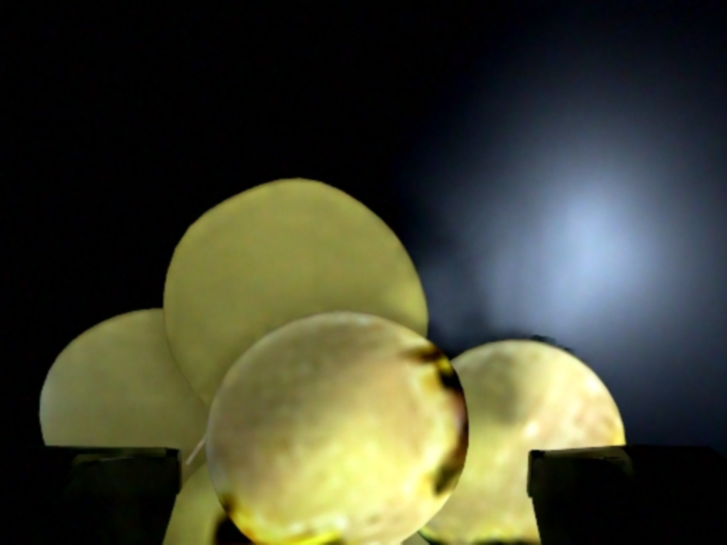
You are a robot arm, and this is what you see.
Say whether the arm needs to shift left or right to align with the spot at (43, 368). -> Confirmed: left.
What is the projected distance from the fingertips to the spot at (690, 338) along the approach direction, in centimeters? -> Around 1.5 cm forward.
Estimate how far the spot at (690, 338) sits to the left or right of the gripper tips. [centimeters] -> Just about 4.8 cm to the right.
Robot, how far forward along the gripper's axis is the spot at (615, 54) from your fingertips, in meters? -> 0.012 m in the pointing direction.
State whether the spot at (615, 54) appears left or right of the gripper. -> Hmm, right.
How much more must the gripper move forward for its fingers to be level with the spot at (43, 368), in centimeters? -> Looks like 1.1 cm.
